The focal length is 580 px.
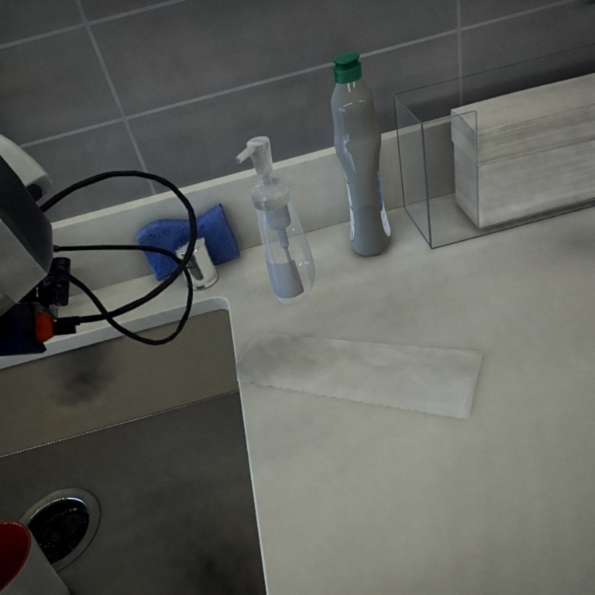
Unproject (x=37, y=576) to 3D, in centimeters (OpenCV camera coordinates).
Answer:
(-25.5, 27.3, 56.3)

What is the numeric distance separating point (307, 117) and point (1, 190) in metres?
0.454

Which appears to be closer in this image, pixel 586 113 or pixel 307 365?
pixel 307 365

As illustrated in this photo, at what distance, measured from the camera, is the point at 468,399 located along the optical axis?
50.4 cm

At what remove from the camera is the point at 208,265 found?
28.16 inches

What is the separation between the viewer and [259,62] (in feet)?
2.156

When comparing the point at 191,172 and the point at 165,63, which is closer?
the point at 165,63

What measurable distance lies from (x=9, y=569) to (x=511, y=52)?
82.5 centimetres

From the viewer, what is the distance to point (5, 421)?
0.768 metres

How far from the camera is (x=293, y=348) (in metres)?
0.603

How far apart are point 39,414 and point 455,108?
0.663 m

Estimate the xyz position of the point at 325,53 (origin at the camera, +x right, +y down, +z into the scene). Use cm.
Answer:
(3.3, -28.1, 66.4)

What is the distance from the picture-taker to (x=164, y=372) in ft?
2.513

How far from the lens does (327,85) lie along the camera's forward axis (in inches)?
27.00

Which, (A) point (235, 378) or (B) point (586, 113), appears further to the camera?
(A) point (235, 378)

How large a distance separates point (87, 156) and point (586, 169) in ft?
1.931

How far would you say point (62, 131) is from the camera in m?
0.663
